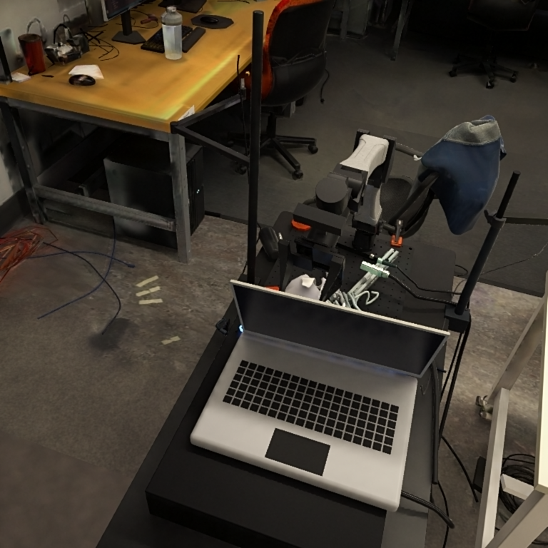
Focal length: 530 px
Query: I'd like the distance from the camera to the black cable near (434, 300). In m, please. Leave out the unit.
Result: 1.42
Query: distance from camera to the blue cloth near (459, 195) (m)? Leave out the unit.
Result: 1.70
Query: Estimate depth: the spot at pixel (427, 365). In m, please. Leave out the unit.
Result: 1.05
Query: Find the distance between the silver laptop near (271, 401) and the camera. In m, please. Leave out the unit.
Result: 1.06
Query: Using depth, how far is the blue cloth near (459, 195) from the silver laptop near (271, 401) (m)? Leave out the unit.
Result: 1.01
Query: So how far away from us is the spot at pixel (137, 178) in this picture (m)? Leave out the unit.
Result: 2.48
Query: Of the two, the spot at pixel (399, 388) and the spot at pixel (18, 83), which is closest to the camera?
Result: spot at pixel (399, 388)
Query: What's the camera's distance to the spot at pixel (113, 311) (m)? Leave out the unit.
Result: 2.38
